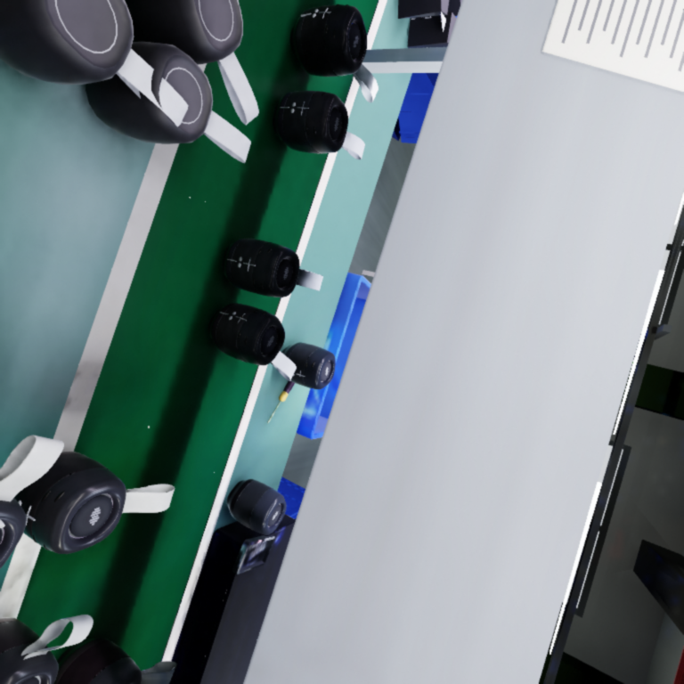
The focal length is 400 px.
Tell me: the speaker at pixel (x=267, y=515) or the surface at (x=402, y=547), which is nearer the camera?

The surface at (x=402, y=547).

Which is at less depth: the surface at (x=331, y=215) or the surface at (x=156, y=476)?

The surface at (x=156, y=476).

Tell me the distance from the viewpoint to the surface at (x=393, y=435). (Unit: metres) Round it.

Approx. 0.57 metres.

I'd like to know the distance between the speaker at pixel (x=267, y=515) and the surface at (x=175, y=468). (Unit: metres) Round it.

Approx. 0.29 metres.

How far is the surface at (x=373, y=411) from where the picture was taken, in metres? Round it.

Approx. 0.57 metres.

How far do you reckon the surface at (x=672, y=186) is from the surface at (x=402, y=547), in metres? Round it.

Approx. 0.64 metres.

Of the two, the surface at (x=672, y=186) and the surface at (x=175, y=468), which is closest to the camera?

The surface at (x=672, y=186).

